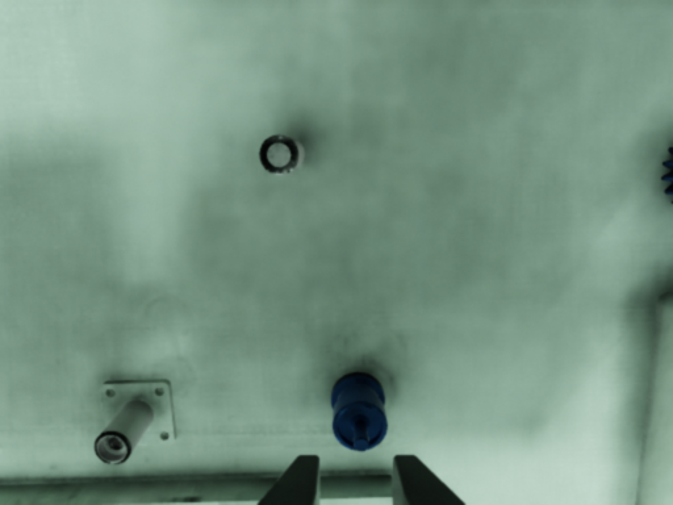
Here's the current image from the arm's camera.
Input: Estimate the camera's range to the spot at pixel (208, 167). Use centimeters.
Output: 11.6 centimeters.
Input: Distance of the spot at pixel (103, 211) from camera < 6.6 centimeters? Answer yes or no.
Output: No.
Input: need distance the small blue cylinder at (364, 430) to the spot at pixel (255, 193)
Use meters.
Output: 0.059 meters.
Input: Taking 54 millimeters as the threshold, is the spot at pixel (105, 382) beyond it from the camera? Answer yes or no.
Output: Yes.
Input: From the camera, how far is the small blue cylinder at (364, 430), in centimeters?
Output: 10.9 centimeters.
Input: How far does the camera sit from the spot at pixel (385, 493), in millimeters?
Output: 125 millimeters.
